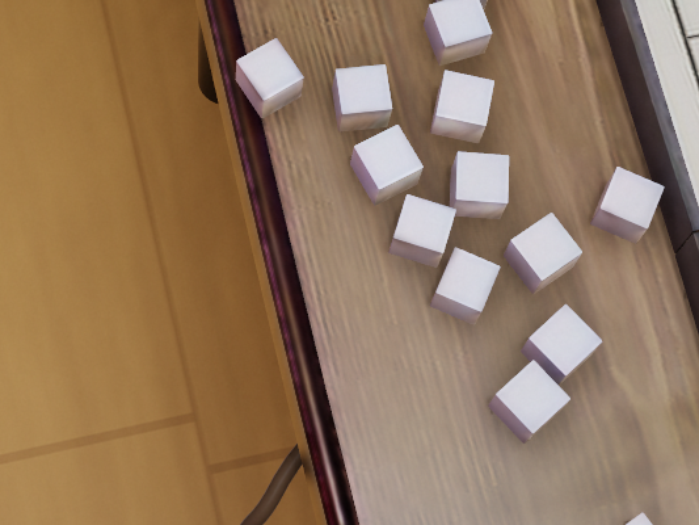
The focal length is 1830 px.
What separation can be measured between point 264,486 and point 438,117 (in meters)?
0.763

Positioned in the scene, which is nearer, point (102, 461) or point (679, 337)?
point (679, 337)

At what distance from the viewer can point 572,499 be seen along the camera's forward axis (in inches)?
14.91

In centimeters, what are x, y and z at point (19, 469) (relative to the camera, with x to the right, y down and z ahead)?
(-20.3, 12.7, 112.3)

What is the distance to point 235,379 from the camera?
1.151 m

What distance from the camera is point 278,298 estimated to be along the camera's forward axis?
0.387m

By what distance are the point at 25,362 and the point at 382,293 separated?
785 mm

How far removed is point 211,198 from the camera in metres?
1.186

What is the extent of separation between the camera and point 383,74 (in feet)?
1.289

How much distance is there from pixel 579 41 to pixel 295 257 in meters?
0.082

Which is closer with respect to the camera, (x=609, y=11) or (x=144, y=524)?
(x=609, y=11)

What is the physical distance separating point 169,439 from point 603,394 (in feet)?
2.533

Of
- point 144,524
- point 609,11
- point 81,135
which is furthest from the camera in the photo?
point 81,135

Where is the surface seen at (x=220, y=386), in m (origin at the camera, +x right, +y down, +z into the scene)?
(-0.081, 0.078, 1.149)

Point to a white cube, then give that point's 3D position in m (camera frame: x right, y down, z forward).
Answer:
[626,206], at (0.059, -0.012, 0.388)

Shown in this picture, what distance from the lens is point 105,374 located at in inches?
45.08

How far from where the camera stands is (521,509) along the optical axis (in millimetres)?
377

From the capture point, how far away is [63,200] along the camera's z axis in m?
1.177
